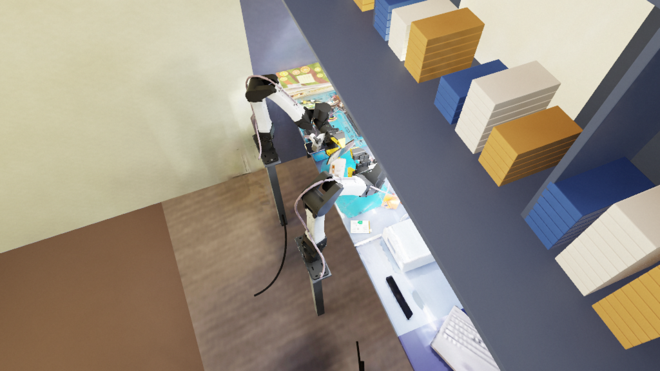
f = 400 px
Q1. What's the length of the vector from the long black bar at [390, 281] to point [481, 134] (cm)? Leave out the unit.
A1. 77.8

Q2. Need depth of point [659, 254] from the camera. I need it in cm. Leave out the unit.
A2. 71.4

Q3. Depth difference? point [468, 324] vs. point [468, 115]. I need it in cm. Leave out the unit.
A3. 45.4

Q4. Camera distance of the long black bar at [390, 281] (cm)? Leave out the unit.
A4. 154.0

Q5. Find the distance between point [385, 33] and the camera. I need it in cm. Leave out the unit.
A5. 126.6

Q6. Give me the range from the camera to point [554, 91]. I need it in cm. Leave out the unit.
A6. 92.8

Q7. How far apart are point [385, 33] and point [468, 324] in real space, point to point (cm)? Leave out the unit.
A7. 105.2

